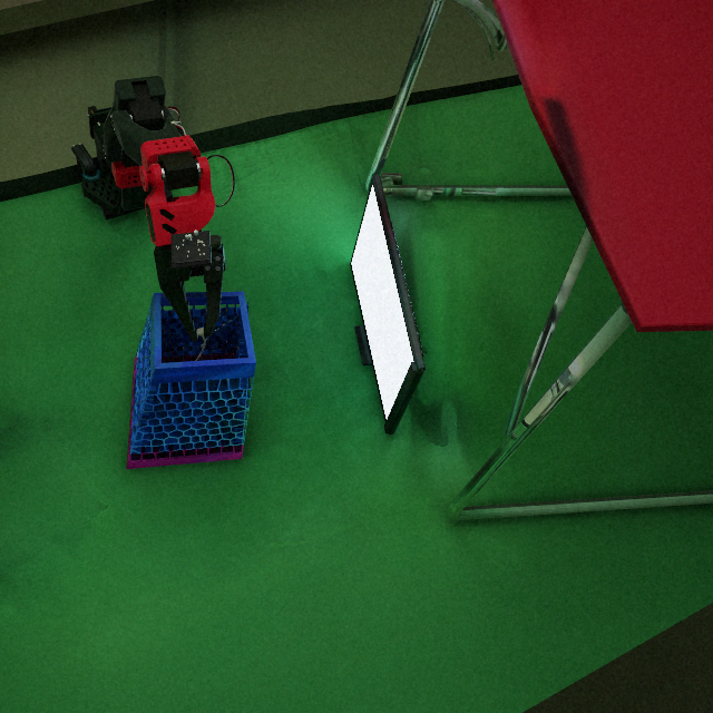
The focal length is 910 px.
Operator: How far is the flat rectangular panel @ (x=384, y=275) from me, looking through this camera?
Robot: 1.03m
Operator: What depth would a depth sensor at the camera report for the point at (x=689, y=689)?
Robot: 1.76m
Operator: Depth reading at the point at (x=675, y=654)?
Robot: 1.79m
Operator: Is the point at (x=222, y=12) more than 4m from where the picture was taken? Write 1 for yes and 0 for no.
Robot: 0
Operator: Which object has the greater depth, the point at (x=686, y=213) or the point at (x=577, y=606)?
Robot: The point at (x=577, y=606)
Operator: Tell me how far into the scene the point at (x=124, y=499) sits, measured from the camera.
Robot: 1.01m
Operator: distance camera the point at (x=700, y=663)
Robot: 1.78m
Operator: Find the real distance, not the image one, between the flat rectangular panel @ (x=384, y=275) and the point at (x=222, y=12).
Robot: 1.67m
